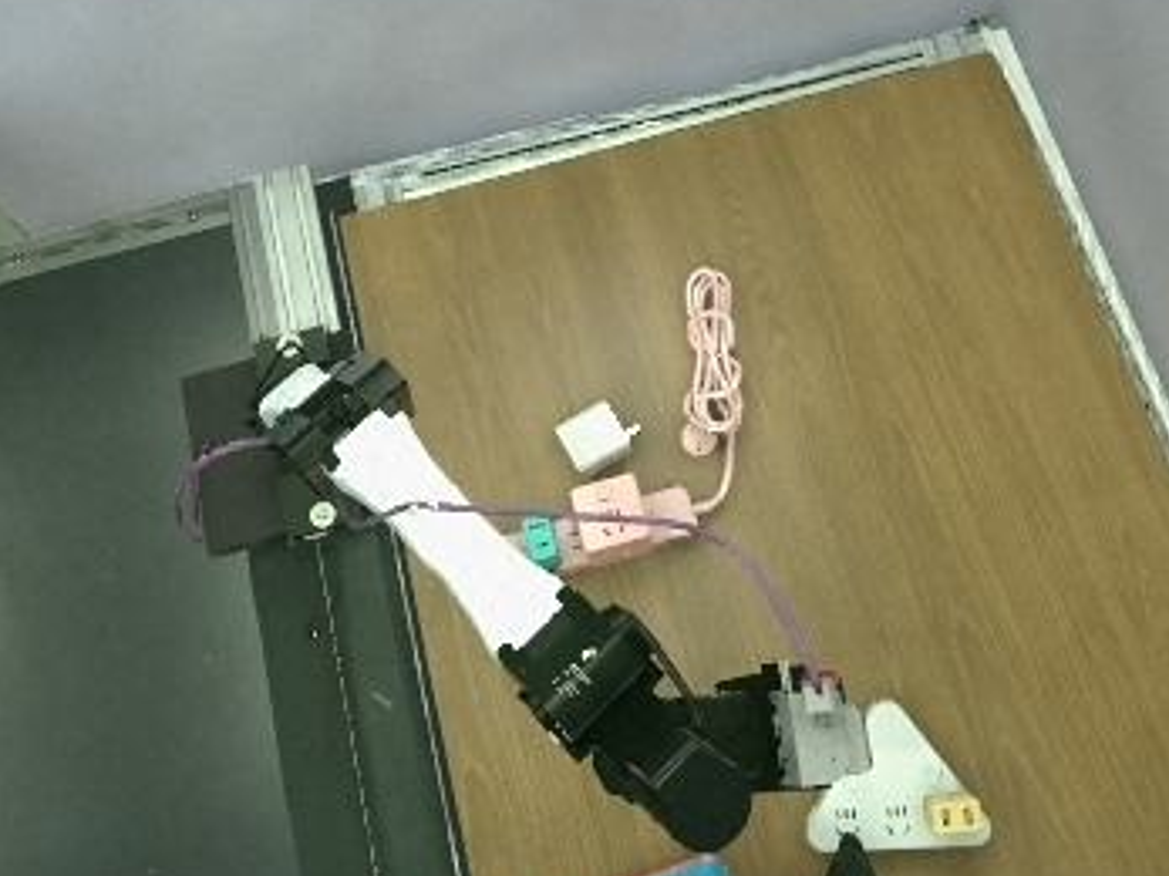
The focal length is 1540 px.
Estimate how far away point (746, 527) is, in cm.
142.2
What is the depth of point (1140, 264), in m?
1.438
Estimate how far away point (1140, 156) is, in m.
1.373
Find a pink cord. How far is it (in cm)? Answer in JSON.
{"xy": [705, 436], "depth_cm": 144.6}
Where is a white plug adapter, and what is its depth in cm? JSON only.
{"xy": [594, 426], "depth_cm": 144.7}
